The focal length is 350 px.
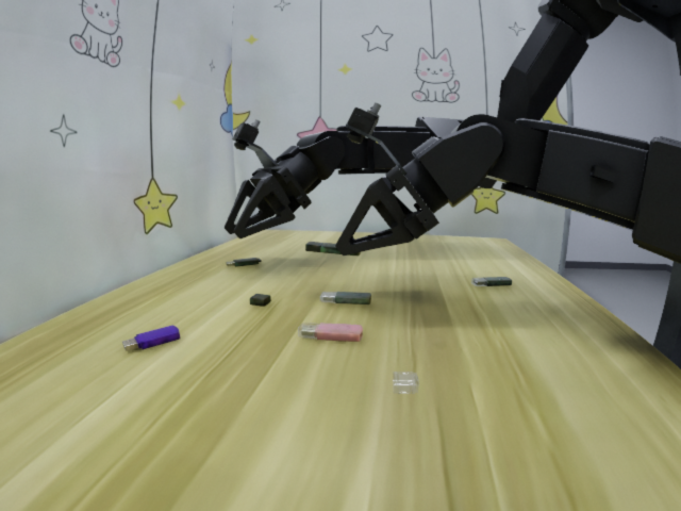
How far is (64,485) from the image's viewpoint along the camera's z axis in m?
0.10

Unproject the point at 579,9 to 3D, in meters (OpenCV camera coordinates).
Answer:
(0.381, -0.393, 0.361)

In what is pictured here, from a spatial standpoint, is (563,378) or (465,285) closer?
(563,378)

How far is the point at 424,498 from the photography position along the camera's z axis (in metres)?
0.12

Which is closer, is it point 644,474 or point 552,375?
point 644,474

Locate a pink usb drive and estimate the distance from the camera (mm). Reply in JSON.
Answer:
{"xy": [356, 331], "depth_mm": 275}

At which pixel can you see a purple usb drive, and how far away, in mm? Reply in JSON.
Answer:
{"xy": [143, 344], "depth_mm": 241}

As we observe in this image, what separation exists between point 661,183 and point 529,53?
409mm

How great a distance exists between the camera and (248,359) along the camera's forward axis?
24.3 cm

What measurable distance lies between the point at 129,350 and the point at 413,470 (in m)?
0.23

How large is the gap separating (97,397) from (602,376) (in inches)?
13.83

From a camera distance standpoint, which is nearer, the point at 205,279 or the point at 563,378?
the point at 563,378

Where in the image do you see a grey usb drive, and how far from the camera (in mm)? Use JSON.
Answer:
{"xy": [352, 300], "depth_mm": 353}

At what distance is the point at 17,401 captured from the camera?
14.7cm

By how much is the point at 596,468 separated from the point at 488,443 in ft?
0.20

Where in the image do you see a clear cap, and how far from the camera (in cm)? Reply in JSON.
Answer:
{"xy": [407, 378], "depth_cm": 20.8}

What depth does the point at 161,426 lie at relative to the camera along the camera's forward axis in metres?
0.16

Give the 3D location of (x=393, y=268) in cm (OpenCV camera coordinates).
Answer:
(7.5, 1.9, 49.2)

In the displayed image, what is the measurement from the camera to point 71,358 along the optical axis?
0.21 meters

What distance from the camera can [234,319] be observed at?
0.31 metres

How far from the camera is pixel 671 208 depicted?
0.533 ft
